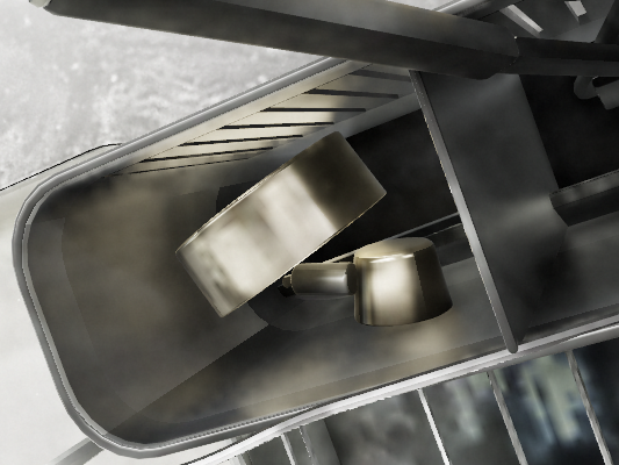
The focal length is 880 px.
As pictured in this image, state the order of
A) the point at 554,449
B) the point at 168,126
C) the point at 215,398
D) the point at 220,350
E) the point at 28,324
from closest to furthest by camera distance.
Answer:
1. the point at 168,126
2. the point at 215,398
3. the point at 220,350
4. the point at 554,449
5. the point at 28,324

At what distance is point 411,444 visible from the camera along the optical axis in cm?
31.5

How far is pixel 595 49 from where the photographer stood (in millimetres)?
171

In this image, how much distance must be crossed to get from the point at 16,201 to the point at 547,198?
300 mm

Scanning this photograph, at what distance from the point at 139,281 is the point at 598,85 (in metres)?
0.118

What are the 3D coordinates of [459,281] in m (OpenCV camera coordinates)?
(0.042, 0.014, 0.244)

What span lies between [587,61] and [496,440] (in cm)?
17.2

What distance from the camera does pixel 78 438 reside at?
1.824 feet

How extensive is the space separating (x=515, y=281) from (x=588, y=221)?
0.374ft

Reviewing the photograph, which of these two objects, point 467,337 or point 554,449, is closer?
point 467,337

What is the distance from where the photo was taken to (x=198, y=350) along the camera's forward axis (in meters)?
0.229

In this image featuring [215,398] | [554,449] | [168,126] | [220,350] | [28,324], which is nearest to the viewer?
[168,126]

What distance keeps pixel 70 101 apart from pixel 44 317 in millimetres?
188

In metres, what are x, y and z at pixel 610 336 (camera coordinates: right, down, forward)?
(0.049, 0.017, 0.144)

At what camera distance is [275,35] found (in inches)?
4.77

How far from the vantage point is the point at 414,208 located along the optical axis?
0.300m

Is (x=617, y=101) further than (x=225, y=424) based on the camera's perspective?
Yes

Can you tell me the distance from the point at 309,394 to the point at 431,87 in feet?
0.212

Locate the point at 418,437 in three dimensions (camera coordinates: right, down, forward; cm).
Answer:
(3.9, 7.3, 31.4)

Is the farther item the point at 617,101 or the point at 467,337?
the point at 617,101

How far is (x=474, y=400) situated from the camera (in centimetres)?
30.5

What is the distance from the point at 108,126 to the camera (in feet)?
1.150

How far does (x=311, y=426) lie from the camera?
32.1cm
